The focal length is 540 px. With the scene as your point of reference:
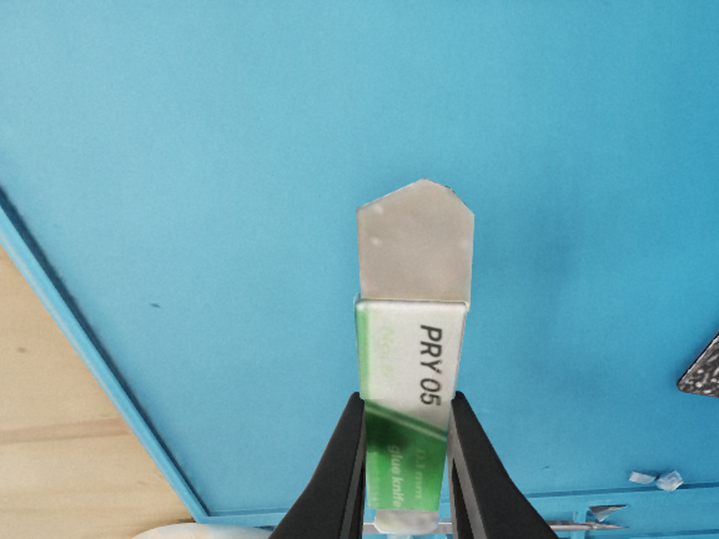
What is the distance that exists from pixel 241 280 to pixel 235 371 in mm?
38

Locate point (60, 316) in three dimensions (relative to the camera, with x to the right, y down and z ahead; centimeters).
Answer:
(-8.3, 1.3, 15.5)

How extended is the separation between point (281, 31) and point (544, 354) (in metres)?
0.11

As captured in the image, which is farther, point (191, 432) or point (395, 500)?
point (191, 432)

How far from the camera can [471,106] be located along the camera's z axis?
11.3cm

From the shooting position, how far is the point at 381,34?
4.15 inches

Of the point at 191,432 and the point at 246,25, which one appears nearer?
the point at 246,25

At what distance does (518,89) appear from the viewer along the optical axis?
0.11m

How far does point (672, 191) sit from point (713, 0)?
4.2 cm

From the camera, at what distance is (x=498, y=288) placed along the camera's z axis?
14.4 centimetres

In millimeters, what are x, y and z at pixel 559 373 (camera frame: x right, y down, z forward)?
(63, 33, 164)

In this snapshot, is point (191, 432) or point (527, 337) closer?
point (527, 337)

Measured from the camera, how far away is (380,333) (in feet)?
0.36

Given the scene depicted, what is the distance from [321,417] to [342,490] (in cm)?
8.8

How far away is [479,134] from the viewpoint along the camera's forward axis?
0.383ft

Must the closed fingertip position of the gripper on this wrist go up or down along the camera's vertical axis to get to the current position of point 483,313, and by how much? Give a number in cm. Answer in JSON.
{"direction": "up", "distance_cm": 2.1}

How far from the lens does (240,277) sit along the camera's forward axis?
14.6 centimetres

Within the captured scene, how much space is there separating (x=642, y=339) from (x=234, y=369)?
123 millimetres

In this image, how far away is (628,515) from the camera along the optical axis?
216mm

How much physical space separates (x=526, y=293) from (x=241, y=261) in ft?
0.25

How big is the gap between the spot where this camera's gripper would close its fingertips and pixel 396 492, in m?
0.03

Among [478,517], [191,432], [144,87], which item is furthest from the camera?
[191,432]

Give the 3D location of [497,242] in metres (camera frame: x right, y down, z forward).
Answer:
(0.035, -0.007, 0.134)

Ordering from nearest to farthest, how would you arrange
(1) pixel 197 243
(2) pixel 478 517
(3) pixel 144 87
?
1. (2) pixel 478 517
2. (3) pixel 144 87
3. (1) pixel 197 243

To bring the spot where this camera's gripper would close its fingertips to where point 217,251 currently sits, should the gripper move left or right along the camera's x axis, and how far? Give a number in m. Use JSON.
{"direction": "left", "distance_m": 0.048}

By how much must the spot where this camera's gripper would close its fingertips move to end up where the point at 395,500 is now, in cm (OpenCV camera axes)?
(-0.2, 3.2, 2.0)

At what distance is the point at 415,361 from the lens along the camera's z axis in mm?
116
